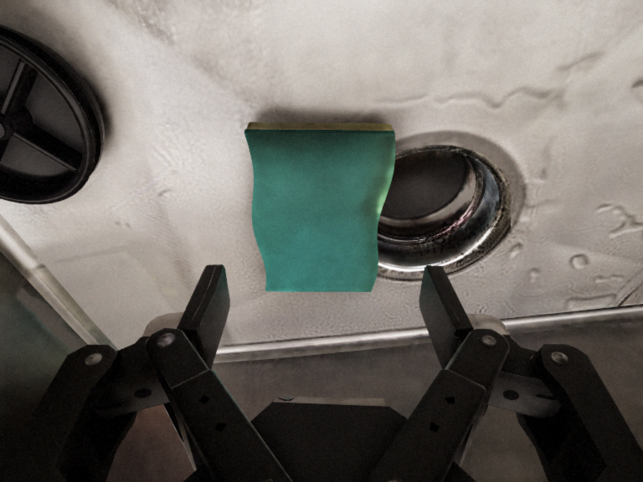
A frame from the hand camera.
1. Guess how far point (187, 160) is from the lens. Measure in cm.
21.5
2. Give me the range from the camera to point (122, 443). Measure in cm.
29.0
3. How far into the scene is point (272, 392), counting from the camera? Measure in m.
0.300
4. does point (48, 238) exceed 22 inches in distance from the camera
no
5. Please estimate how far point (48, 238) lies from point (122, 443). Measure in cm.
15.5
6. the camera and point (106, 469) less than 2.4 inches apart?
no
